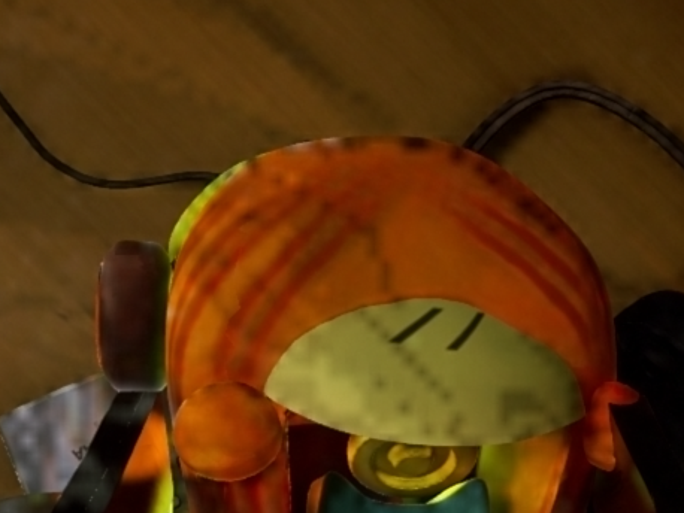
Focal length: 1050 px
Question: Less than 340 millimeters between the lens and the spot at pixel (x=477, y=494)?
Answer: yes

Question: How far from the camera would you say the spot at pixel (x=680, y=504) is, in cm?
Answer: 13.5 centimeters

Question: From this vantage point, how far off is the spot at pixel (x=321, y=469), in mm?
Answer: 181 millimeters

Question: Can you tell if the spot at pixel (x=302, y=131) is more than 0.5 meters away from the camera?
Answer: no

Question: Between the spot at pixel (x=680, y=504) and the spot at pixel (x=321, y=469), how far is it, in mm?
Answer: 66 millimeters

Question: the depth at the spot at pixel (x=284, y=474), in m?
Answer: 0.152 meters

